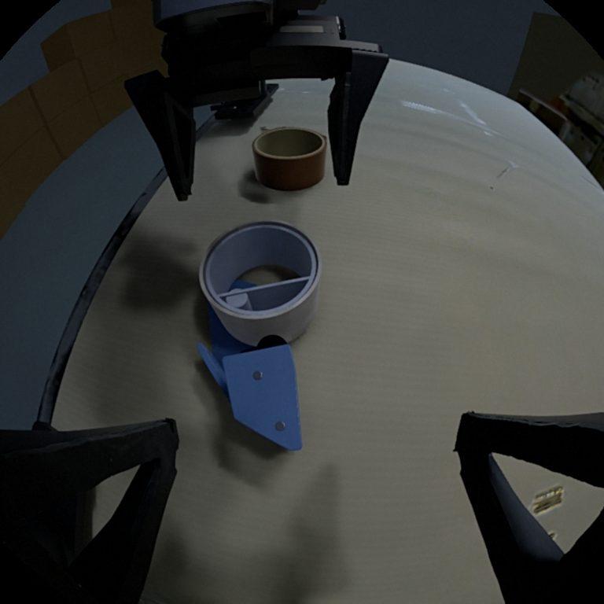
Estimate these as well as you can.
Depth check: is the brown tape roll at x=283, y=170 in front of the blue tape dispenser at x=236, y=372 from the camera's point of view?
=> No.
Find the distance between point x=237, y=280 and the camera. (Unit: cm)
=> Approx. 21.9 cm.
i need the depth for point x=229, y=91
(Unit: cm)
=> Approx. 13.4 cm.
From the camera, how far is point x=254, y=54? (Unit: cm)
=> Approx. 9.4 cm.
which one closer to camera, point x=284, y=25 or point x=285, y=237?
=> Point x=284, y=25.
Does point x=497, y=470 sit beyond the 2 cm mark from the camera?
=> Yes.
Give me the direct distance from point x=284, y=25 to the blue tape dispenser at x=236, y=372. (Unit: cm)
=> Approx. 18.7 cm.
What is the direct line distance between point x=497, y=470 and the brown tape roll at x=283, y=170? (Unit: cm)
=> Approx. 29.0 cm.
